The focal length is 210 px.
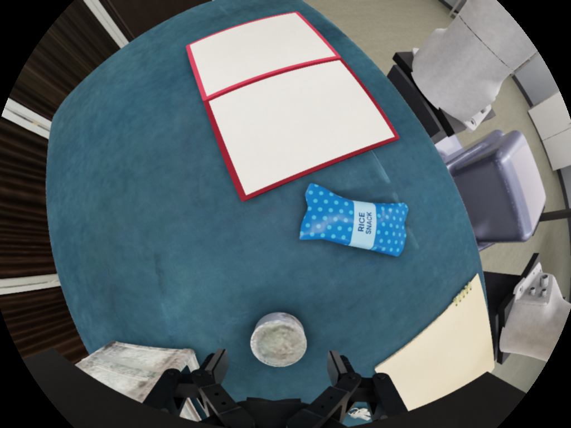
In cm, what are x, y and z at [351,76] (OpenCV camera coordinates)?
(9.6, -20.1, 24.7)

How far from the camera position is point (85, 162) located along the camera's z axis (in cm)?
23.7

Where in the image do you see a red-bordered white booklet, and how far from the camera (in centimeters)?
(265, 118), 23.7 centimeters

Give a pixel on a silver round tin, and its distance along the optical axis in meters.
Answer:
(273, 317), 0.199 meters

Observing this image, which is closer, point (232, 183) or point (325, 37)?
point (232, 183)

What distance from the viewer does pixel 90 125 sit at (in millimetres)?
246

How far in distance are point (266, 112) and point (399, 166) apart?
183 millimetres

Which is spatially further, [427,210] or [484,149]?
[484,149]

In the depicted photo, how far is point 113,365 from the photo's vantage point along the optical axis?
138 millimetres

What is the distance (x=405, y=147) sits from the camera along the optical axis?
0.781 ft

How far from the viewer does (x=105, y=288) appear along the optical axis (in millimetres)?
214

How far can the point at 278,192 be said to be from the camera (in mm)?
230

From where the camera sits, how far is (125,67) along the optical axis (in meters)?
0.261

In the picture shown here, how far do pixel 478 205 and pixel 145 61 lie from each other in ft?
2.478

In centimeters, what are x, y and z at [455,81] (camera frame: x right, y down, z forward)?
(24.0, -18.8, 17.9)

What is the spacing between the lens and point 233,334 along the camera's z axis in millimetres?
212

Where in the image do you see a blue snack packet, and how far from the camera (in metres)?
[369, 231], 0.208 metres

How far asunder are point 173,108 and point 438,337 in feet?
1.670

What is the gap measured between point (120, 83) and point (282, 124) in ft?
1.155

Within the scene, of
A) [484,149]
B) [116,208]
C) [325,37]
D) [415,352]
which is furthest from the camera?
[484,149]
